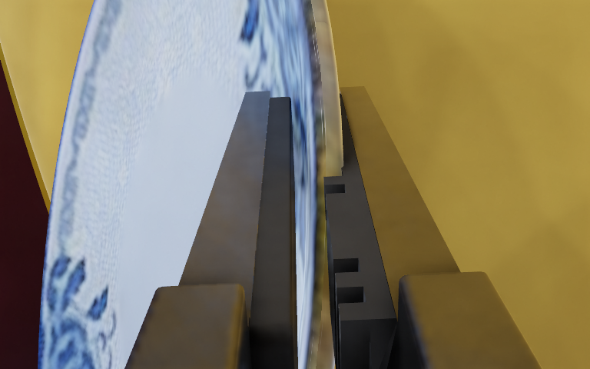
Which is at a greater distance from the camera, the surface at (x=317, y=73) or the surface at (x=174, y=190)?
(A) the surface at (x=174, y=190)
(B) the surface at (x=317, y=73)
A
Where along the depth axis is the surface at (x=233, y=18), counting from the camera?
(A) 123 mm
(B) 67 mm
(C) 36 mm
A
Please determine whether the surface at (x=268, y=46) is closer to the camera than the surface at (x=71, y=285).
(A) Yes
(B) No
A
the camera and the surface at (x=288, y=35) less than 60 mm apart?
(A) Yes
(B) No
B
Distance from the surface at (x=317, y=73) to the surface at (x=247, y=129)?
13 mm
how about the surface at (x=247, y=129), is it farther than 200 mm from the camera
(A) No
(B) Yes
A
